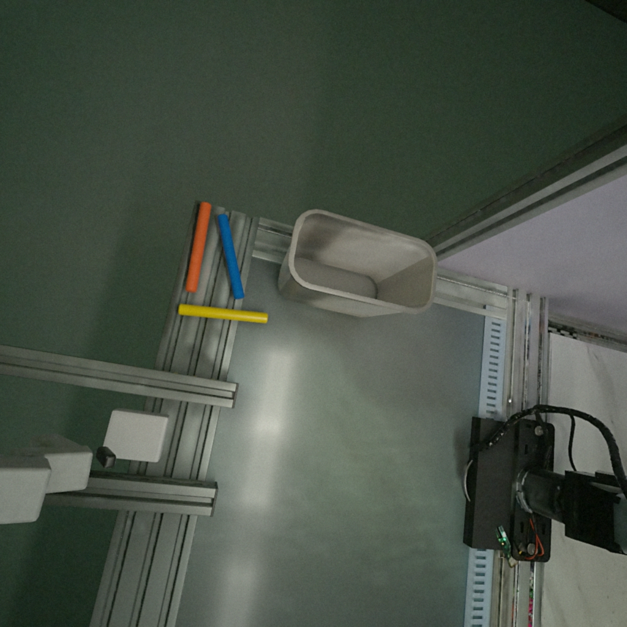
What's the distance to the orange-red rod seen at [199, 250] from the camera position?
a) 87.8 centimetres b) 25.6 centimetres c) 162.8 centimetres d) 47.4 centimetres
d) 47.4 centimetres
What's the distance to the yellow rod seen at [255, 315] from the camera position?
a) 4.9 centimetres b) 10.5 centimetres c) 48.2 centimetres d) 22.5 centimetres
c) 48.2 centimetres
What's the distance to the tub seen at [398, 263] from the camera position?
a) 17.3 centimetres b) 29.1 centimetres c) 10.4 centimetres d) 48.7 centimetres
d) 48.7 centimetres
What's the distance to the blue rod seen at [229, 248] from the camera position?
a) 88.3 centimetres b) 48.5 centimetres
b) 48.5 centimetres
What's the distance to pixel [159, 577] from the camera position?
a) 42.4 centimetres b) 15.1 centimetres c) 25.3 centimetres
a) 42.4 centimetres
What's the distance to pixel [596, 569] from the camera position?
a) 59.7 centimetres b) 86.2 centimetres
a) 59.7 centimetres
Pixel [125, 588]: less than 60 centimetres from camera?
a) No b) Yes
b) Yes
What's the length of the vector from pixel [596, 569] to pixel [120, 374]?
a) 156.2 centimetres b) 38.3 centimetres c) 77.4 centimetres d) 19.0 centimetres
c) 77.4 centimetres
